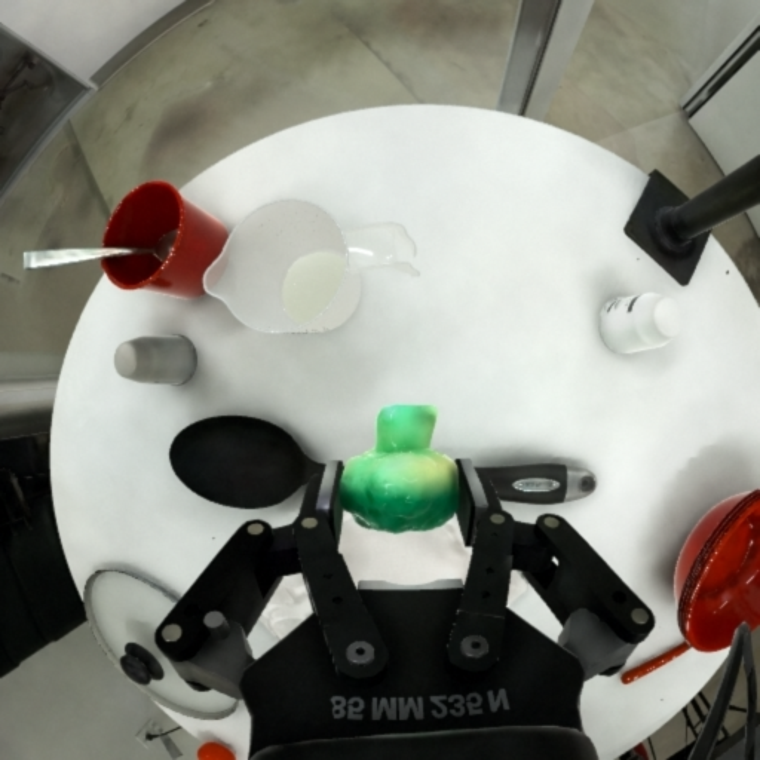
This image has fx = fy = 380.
**Question:** Would you mind estimating how wide the green broccoli at (368,483) is?
**Answer:** around 4.6 cm

